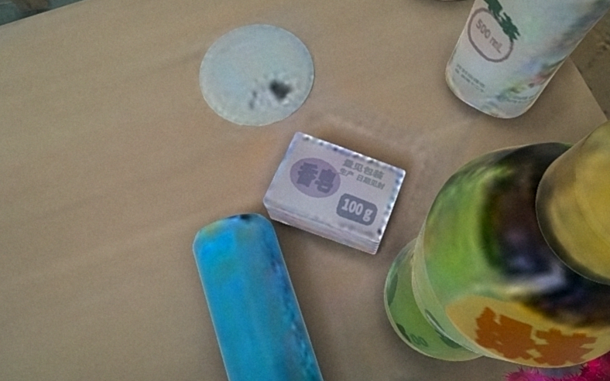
In this image, the depth of the soap box at 312,198 is roughly 26.6 cm.
The estimated depth of the spot at 314,54 from the camera is 33.6 cm.
The spot at 365,340 has a depth from the camera of 27.4 cm.
